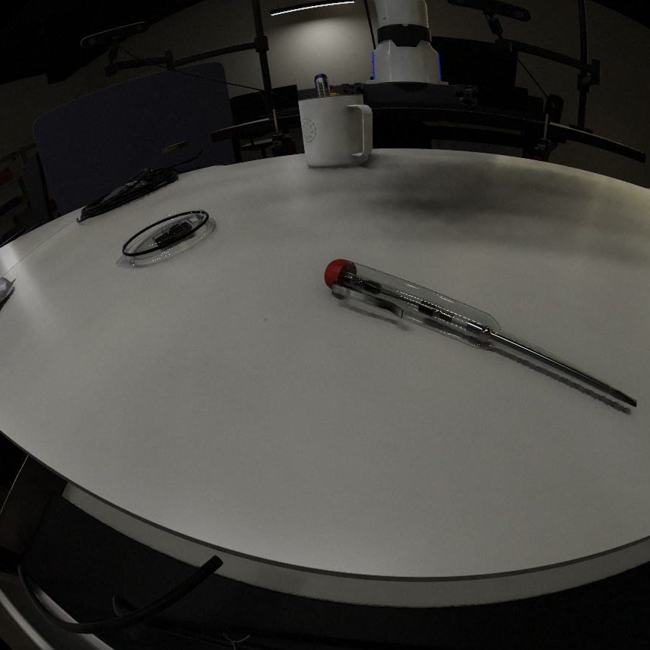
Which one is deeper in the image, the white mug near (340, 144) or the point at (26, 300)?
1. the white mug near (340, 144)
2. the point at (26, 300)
1
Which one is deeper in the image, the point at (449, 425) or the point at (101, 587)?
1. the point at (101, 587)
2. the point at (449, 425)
1
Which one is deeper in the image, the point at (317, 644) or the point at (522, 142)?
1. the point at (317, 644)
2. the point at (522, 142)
2
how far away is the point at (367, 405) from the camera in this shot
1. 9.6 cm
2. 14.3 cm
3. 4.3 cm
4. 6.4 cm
1
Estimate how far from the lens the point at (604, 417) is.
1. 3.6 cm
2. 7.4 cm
2
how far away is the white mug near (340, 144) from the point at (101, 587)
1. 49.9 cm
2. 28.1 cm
1
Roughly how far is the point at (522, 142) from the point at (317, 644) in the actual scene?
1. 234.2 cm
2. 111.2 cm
2
